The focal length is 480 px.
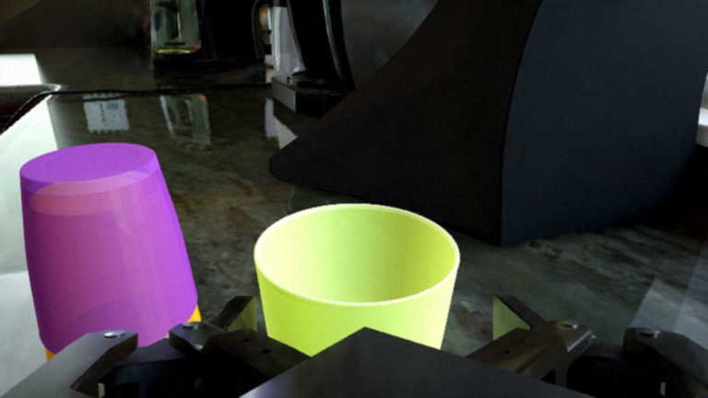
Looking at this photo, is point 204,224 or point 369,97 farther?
point 369,97

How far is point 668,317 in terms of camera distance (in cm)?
27.9

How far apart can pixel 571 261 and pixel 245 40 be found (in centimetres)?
96.7

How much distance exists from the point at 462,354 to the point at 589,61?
20.8cm

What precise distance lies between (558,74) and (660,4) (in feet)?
0.342

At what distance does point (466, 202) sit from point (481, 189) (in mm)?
16

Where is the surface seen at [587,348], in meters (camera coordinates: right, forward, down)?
(0.062, 0.128, 0.040)

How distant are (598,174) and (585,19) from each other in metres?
0.116

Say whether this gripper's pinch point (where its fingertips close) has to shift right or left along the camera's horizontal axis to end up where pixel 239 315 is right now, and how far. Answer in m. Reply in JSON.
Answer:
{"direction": "left", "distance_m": 0.043}

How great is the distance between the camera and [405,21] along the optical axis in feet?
2.269

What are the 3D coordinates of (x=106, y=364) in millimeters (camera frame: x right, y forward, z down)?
(-56, 110, 38)

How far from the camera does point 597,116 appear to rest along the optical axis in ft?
1.115

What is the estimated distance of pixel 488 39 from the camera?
1.195 feet

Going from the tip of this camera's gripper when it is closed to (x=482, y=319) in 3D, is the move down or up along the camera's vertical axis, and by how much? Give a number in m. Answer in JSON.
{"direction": "down", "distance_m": 0.024}

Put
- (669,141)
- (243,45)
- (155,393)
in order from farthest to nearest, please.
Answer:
(243,45), (669,141), (155,393)

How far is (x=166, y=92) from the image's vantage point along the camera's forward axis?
84.4cm

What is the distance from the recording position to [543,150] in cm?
32.7

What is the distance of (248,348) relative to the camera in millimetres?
101

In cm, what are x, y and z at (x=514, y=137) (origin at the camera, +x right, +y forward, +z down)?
(10.3, 31.0, -3.9)

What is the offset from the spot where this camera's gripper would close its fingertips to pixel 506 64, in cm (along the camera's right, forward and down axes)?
(9.1, 12.3, -13.1)

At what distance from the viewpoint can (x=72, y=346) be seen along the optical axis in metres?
0.114

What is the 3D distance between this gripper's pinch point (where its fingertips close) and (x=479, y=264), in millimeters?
162

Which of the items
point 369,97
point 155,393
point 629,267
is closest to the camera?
point 155,393

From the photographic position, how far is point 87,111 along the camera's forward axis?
2.323 ft

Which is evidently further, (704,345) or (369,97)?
(369,97)

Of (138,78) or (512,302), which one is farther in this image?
(138,78)

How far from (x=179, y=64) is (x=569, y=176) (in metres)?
0.918
